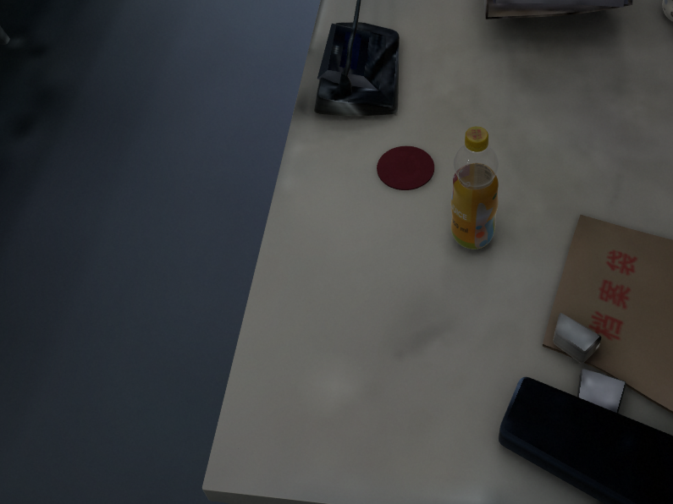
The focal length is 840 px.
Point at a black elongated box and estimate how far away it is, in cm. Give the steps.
Location: (628, 457)
Edge pixels: (580, 490), (612, 411)
Span in the image = √((612 - 580)² + (490 - 411)²) = 85 px
Physical span ≈ 10.1 cm
Distance from the camera = focal length · physical span / span in the image = 840 · 10.1 / 85 = 99.8 cm
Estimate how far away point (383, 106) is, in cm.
137.5
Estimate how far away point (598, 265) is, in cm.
117.8
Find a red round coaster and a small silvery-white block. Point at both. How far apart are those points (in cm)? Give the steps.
Red round coaster: pixel (396, 172), depth ≈ 130.9 cm
Small silvery-white block: pixel (572, 332), depth ≈ 107.9 cm
Gap across the image ≈ 31.0 cm
Depth gap = 130.9 - 107.9 = 23.0 cm
Distance = √(gap across the image² + depth gap²) = √(31.0² + 23.0²) = 38.6 cm
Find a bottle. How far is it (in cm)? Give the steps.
Location: (471, 198)
Edge pixels: (451, 195), (497, 195)
Span in the image = 497 - 451 = 46 px
Physical span ≈ 6.4 cm
Distance from the camera = focal length · physical span / span in the image = 840 · 6.4 / 46 = 116.9 cm
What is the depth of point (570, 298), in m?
1.147
